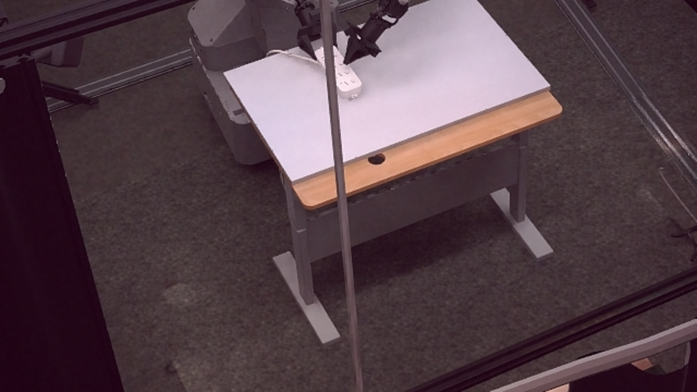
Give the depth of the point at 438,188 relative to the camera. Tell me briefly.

About 4.63 metres.

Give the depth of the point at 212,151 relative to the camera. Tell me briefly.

About 5.25 metres.

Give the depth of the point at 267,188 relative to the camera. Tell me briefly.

About 5.11 metres.

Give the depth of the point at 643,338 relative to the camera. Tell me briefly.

About 4.60 metres.

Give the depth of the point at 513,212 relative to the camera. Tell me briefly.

About 4.90 metres.

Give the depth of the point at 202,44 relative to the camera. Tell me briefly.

About 5.09 metres.

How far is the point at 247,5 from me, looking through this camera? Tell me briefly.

Roughly 4.95 metres from the viewpoint.

